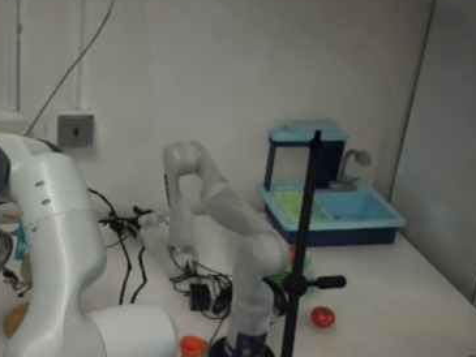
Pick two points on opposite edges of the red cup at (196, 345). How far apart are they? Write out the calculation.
True size ≈ 6.8 cm
Edge pixels: (179, 345), (207, 345)
Size in pixels = 207 - 179 = 28 px
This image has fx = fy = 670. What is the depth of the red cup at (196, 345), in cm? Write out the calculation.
Distance from the camera = focal length · true size / size in pixels = 670 · 6.8 / 28 = 162.7 cm
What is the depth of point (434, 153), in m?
2.09
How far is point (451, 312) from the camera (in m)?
1.87
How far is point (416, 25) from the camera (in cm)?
211.2
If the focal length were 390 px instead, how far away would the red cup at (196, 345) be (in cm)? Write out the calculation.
Distance from the camera = focal length · true size / size in pixels = 390 · 6.8 / 28 = 94.7 cm
